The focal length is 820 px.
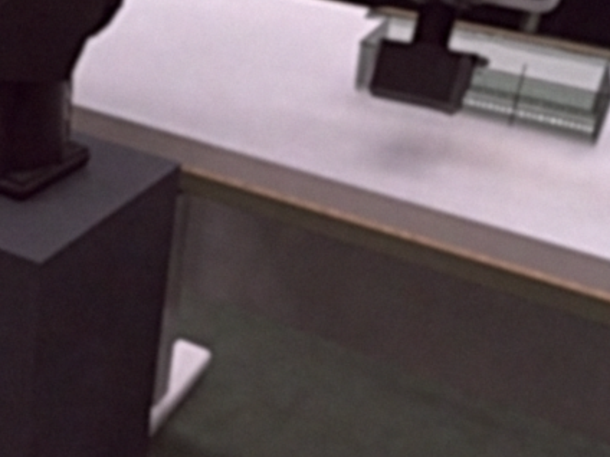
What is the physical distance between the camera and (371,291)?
104.1 centimetres

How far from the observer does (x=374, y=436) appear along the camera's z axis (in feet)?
4.210

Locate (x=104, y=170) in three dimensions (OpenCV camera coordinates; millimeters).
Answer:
(-113, -33, 454)

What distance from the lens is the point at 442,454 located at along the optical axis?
4.181 ft

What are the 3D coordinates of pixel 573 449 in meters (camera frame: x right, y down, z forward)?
(0.389, 0.318, 1.340)

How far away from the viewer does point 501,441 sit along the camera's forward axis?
1324mm

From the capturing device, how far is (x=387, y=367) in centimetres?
144.3

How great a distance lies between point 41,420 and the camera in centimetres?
40.9

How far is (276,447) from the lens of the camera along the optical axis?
4.012ft

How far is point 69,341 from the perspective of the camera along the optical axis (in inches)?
16.23

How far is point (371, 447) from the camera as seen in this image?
1260 millimetres
